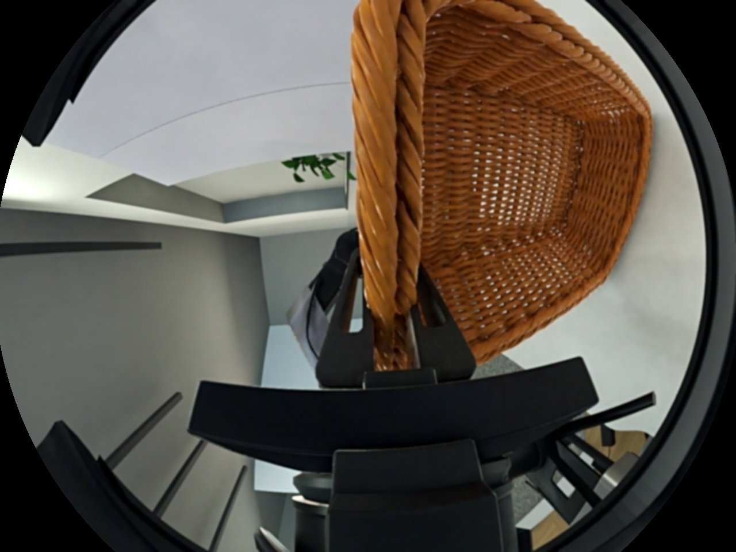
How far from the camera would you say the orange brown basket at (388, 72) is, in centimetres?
4.4 centimeters
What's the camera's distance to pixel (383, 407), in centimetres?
5.0 centimeters
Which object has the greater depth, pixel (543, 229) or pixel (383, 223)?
pixel (543, 229)
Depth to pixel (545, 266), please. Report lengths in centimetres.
19.5 centimeters
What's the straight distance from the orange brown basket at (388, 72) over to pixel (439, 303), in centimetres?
7.3 centimeters
